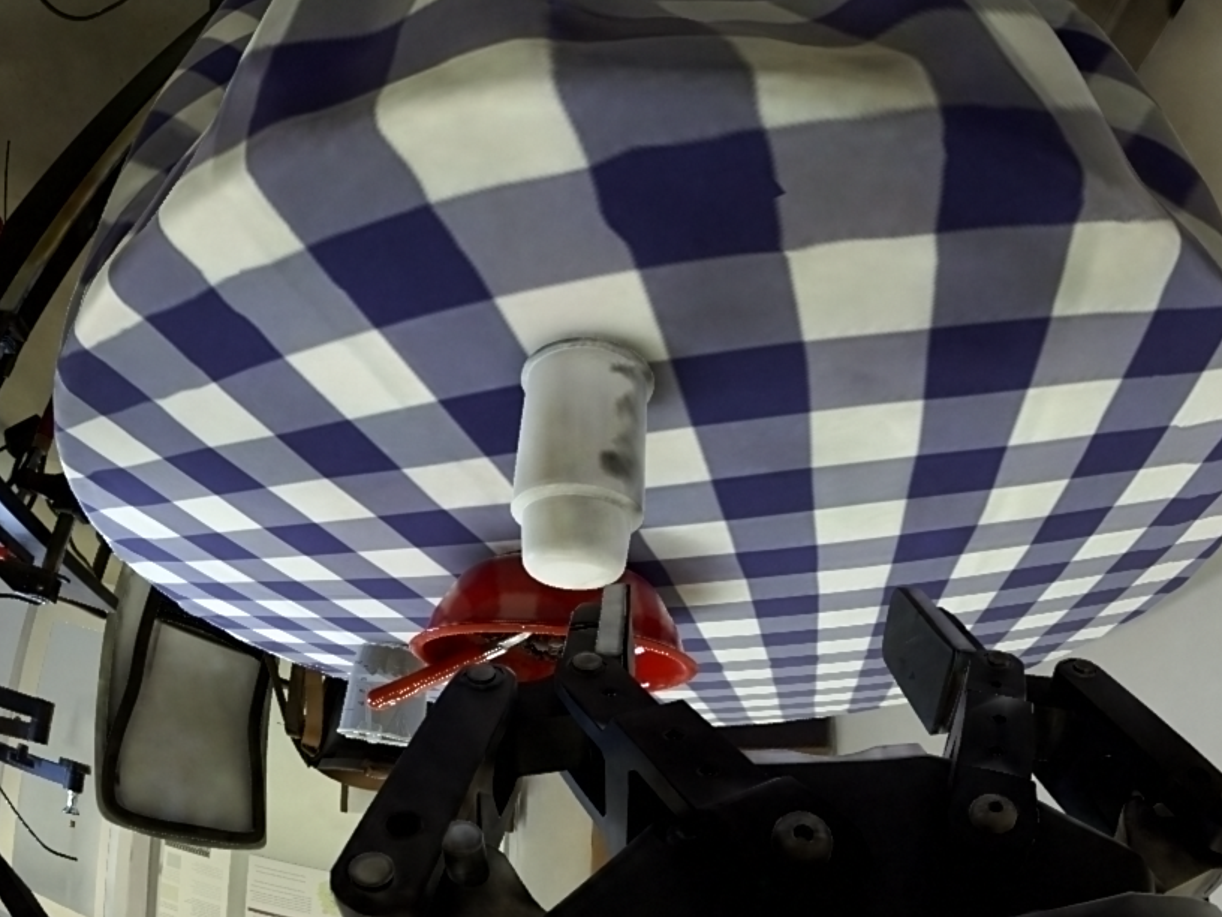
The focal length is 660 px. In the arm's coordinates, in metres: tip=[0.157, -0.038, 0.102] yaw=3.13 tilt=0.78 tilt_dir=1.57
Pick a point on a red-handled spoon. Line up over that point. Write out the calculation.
Red-handled spoon: pixel (441, 669)
Spot straight below the gripper: (741, 356)
Gap right in the image ≈ -0.146 m
Gap up in the image ≈ -0.216 m
Image right, in the arm's axes = (cos(yaw), sin(yaw)) = (cos(3.13), sin(3.13)) = (-1.000, 0.012)
Image up, in the arm's axes = (-sin(yaw), cos(yaw)) = (-0.012, -1.000)
Move = gap right · image right + gap up · image up = -0.146 · (-1.000, 0.012) + (-0.216) · (-0.012, -1.000) = (0.149, 0.214) m
New position = tip + move = (0.157, -0.038) + (0.149, 0.214) = (0.306, 0.176) m
Distance to move = √(0.149² + 0.214²) = 0.261 m
Lined up already (within 0.02 m)? 0.261 ≥ 0.02, so no
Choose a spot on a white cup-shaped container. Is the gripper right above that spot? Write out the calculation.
White cup-shaped container: pixel (595, 420)
Spot straight below the gripper: (741, 356)
Gap right in the image ≈ -0.046 m
Gap up in the image ≈ 0.005 m (measured parallel to the ground, though from here the point appears below the landing spot)
Image right, in the arm's axes = (cos(yaw), sin(yaw)) = (cos(3.13), sin(3.13)) = (-1.000, 0.012)
Image up, in the arm's axes = (-sin(yaw), cos(yaw)) = (-0.012, -1.000)
Move = gap right · image right + gap up · image up = -0.046 · (-1.000, 0.012) + 0.005 · (-0.012, -1.000) = (0.046, -0.006) m
New position = tip + move = (0.157, -0.038) + (0.046, -0.006) = (0.203, -0.044) m
Distance to move = √(0.046² + (-0.006)²) = 0.046 m
Lined up (within 0.02 m)? 0.046 ≥ 0.02, so no
